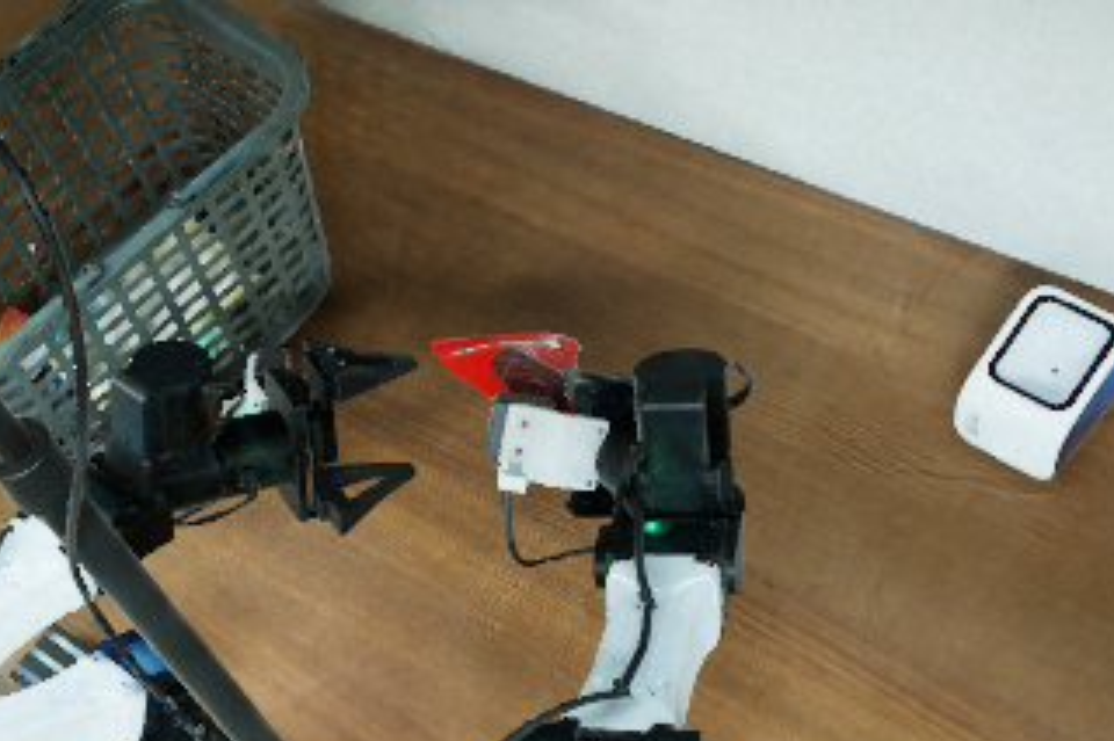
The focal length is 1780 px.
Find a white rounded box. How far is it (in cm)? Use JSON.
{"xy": [1032, 401], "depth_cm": 138.6}
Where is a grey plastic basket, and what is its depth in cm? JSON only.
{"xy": [280, 290], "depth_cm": 172.4}
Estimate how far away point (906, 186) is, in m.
1.554
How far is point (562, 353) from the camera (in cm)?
137.3
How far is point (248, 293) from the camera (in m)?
1.620
